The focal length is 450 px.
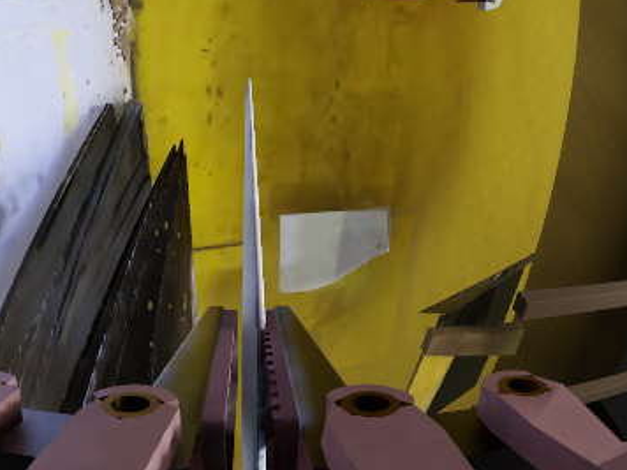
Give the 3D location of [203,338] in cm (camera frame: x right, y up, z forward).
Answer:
(-2.0, -1.9, 7.7)

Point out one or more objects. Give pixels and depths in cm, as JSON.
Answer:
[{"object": "stained baking tray", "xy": [159, 356], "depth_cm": 32.1}]

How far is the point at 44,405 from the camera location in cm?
17.6

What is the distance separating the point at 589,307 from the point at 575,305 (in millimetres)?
35

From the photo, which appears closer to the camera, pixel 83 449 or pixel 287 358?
pixel 83 449

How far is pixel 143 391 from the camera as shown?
0.139 ft

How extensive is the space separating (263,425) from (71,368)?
195mm

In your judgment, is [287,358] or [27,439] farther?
[287,358]

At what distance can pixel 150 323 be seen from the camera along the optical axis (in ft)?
1.044

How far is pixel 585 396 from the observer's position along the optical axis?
0.702m

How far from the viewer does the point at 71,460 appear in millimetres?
28

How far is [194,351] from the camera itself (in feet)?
0.232

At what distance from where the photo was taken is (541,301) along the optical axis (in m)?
0.561

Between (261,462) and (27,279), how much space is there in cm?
19.7

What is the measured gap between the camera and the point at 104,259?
29.2 centimetres

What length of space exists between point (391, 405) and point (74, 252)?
254mm

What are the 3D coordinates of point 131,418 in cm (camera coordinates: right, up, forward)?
(-1.6, -1.7, 3.6)
